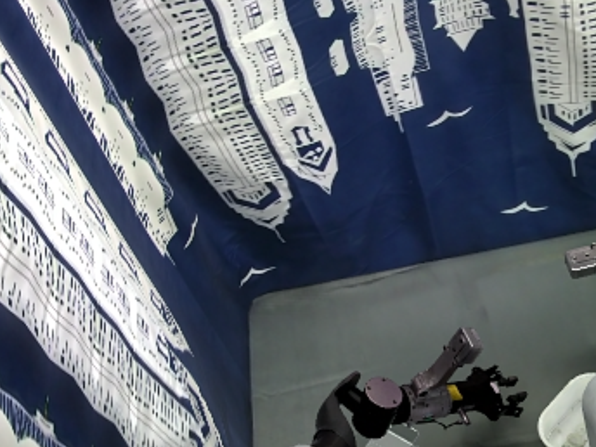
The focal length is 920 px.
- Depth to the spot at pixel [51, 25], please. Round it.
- 1.1 m
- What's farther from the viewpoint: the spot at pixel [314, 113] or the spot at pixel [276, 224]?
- the spot at pixel [276, 224]
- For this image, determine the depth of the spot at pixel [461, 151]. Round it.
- 1.6 m
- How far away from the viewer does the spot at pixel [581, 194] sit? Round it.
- 1.7 m
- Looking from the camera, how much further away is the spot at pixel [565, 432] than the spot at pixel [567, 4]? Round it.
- 0.2 m
